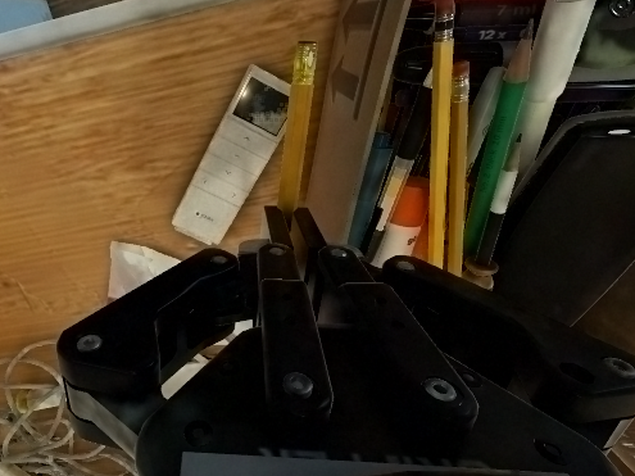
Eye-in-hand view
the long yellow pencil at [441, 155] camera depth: 23.2 cm
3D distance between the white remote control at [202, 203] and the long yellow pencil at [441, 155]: 15.8 cm
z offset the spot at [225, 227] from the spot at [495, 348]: 17.2 cm
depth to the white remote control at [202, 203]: 28.6 cm
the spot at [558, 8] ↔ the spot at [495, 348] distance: 15.5 cm
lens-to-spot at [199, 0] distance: 24.1 cm
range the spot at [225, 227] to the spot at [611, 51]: 22.7 cm
